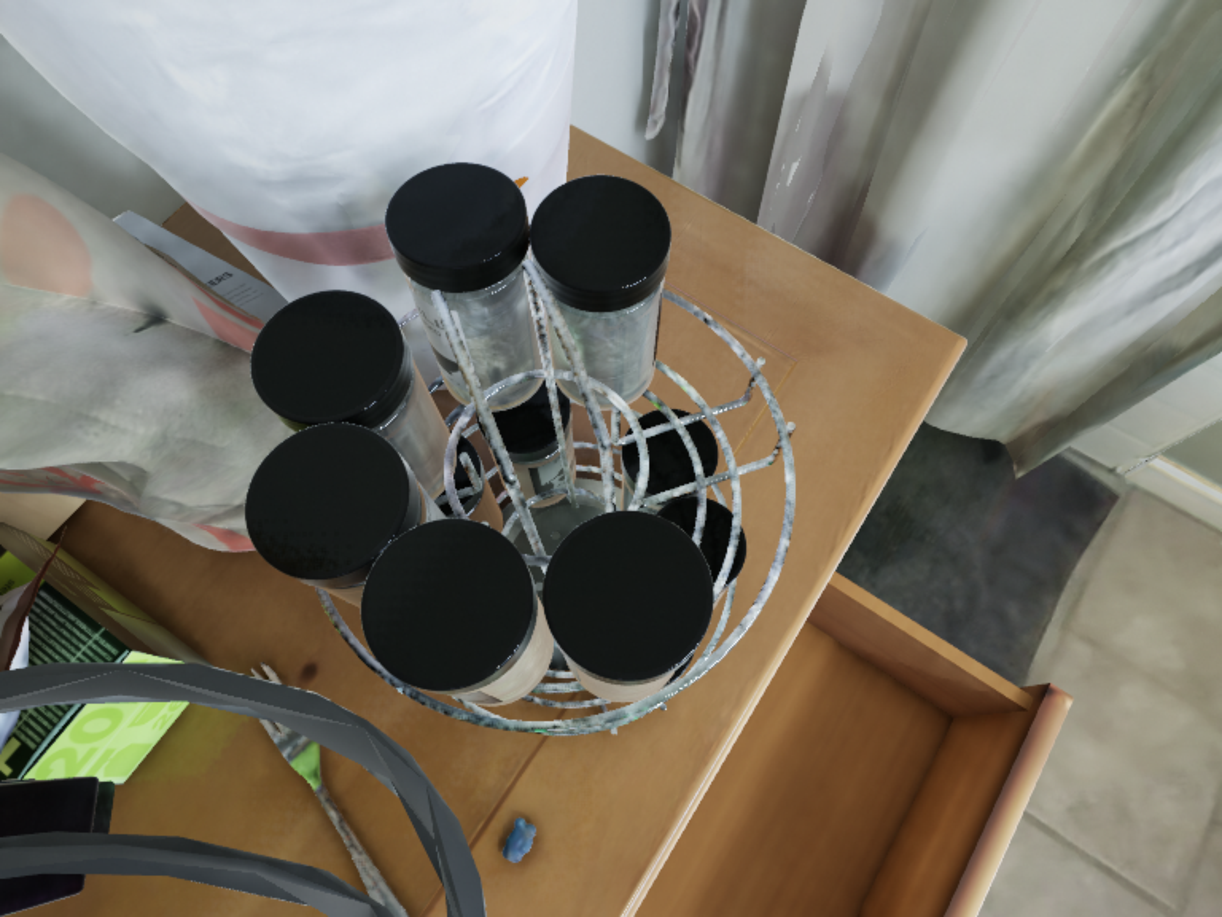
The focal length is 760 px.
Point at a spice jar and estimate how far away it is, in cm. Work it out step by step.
Pixel: (638, 602)
Edges: (566, 659), (688, 536)
Span in pixels = √((688 − 566)² + (659 − 536)²) = 173 px
Real span ≈ 4.5 cm
Depth = focal length × real span ÷ span in pixels = 760 × 4.5 ÷ 173 = 19.8 cm
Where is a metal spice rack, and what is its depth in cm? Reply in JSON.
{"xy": [557, 524], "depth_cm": 43.6}
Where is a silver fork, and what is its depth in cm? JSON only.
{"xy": [291, 747], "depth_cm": 40.1}
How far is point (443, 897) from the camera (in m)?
0.378
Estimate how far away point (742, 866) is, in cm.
60.5
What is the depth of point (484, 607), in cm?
19.5
